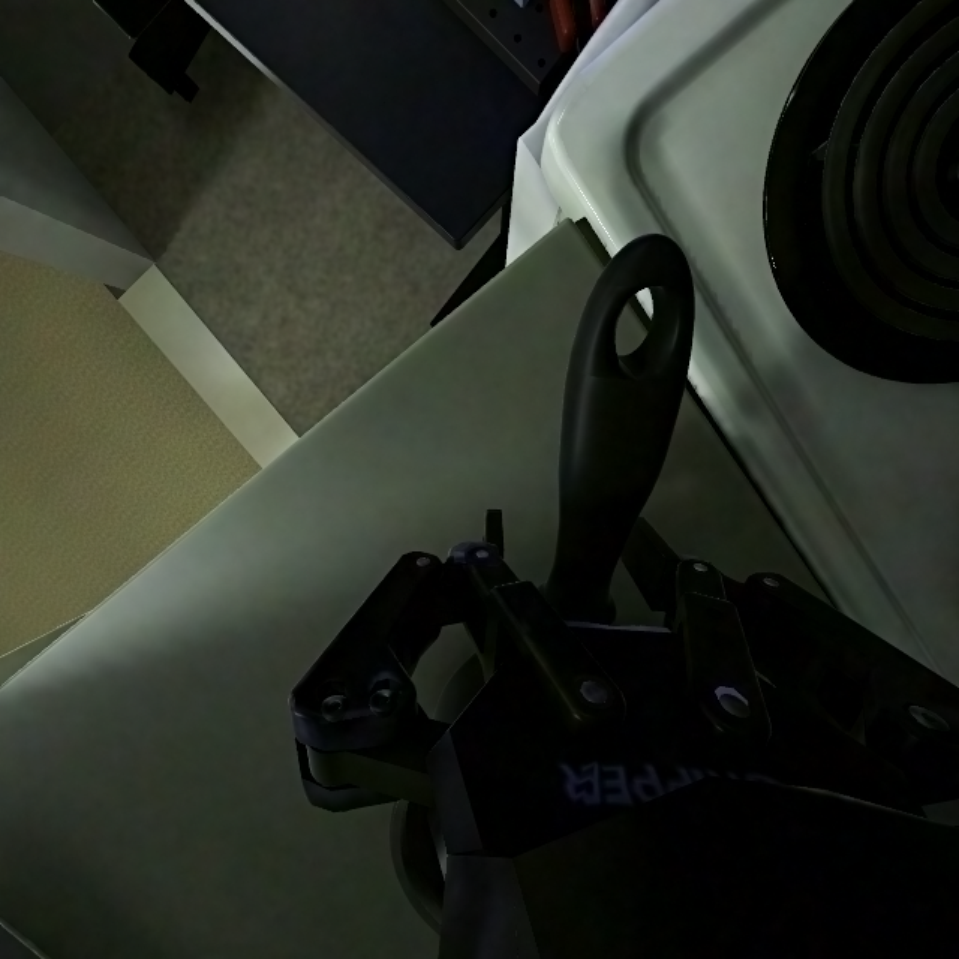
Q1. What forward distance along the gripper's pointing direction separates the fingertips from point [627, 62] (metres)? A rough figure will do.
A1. 0.07

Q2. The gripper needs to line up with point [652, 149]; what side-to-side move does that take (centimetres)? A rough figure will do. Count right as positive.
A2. 4

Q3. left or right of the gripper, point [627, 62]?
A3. right

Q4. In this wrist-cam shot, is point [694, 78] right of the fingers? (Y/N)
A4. Y

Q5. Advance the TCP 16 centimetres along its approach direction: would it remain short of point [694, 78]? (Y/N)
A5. N

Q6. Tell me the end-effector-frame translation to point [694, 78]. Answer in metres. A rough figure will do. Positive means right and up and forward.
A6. (0.06, 0.19, 0.07)

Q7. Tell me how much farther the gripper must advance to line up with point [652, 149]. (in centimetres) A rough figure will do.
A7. 7

